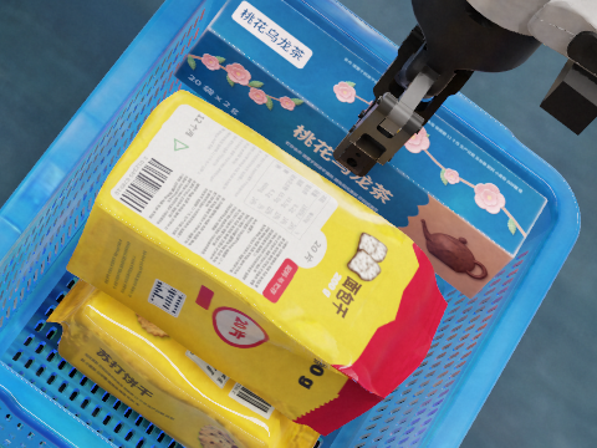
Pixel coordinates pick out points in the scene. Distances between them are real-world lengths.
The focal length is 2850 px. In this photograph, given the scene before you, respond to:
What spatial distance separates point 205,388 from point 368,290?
10.3 centimetres

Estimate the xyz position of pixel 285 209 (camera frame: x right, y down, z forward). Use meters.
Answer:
(-0.007, -0.008, 1.513)

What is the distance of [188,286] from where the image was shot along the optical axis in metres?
1.496

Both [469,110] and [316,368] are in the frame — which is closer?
[316,368]

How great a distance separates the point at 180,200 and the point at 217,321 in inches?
2.63

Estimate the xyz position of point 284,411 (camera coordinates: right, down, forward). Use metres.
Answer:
(-0.008, 0.100, 1.529)

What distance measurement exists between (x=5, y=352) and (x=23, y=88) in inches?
6.99

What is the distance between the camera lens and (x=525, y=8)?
1.416 metres

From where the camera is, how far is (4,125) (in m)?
1.625

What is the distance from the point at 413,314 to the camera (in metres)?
1.531

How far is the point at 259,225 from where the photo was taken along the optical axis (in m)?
1.502

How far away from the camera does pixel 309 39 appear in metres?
1.580

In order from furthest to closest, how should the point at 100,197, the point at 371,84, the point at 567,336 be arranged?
the point at 567,336 → the point at 371,84 → the point at 100,197

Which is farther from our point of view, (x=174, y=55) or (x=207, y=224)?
(x=174, y=55)

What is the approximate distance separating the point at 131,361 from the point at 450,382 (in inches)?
6.94

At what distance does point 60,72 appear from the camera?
5.447 feet

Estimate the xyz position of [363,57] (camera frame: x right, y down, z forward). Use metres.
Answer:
(0.037, -0.095, 1.630)

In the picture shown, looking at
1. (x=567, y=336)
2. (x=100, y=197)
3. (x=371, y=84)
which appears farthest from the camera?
(x=567, y=336)

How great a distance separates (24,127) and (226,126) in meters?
0.152

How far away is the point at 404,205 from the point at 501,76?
0.254m

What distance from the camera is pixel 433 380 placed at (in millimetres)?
1584

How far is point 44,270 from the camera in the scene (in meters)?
1.567
